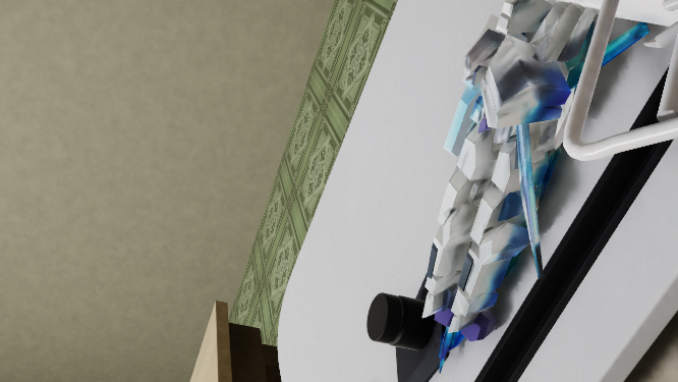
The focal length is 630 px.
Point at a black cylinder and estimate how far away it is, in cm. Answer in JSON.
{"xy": [415, 333], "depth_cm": 35.9}
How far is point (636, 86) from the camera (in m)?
0.26
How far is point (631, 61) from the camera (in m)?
0.26
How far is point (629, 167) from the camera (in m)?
0.26
